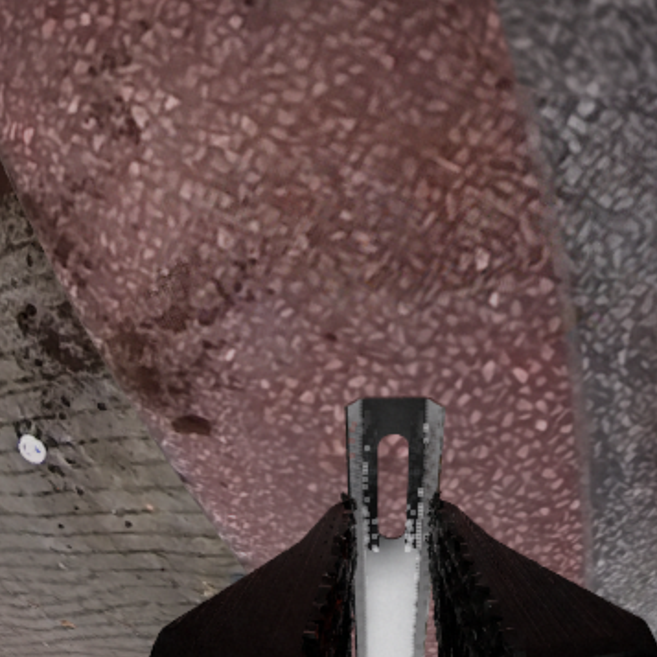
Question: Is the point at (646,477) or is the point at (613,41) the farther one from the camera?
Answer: The point at (646,477) is the farther one.

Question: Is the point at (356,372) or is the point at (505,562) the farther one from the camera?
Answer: The point at (356,372) is the farther one.

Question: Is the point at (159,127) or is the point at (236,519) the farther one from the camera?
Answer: The point at (236,519) is the farther one.

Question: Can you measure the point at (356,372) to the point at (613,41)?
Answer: My estimate is 160 mm.

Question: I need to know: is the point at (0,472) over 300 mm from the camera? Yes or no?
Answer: yes

